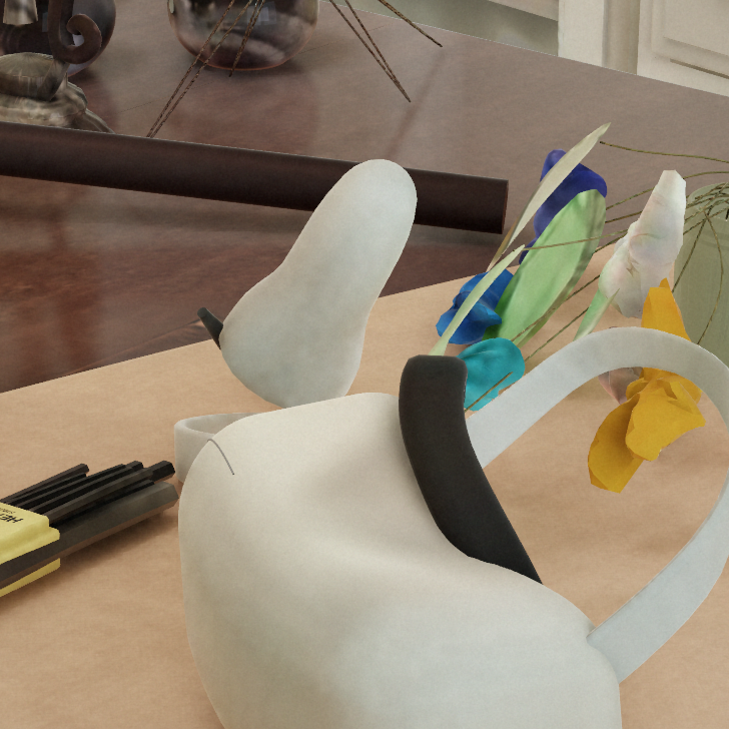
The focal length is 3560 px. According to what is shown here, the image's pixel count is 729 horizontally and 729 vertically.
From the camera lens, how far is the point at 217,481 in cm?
107.6

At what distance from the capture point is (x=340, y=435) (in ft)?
3.591

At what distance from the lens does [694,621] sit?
1.180 m

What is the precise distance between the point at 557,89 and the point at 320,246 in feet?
1.780

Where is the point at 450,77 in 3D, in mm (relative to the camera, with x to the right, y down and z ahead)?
(43, -143, 1780)

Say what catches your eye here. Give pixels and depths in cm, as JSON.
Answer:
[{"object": "long black rod", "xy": [211, 170], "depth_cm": 154.7}, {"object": "white vr headset", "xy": [357, 627], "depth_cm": 99.2}]

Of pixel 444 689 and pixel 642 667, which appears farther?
pixel 642 667

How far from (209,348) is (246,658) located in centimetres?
38.3

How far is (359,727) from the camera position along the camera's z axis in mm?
993

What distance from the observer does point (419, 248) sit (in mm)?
1540

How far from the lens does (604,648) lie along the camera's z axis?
101.0 centimetres

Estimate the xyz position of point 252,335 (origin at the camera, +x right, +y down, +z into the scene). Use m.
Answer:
(-0.040, -0.010, 1.264)

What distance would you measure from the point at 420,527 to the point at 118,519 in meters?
0.205

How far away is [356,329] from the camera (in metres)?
1.265

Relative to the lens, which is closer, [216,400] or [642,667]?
[642,667]

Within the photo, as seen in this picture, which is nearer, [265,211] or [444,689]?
[444,689]

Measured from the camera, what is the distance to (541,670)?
0.996 m

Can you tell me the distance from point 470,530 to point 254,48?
0.762 meters
